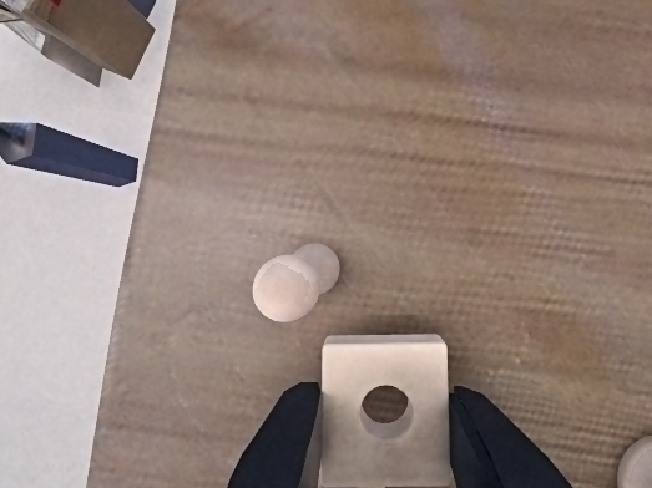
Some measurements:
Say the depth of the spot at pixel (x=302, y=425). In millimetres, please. 87 mm
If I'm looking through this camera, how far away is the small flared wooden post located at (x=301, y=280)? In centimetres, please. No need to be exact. 8 cm
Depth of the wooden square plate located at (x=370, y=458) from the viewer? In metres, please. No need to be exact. 0.10 m
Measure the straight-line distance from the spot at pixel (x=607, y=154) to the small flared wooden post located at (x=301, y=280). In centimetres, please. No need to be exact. 17 cm
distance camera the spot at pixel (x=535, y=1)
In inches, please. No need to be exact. 5 in
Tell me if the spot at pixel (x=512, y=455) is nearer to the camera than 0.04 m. No
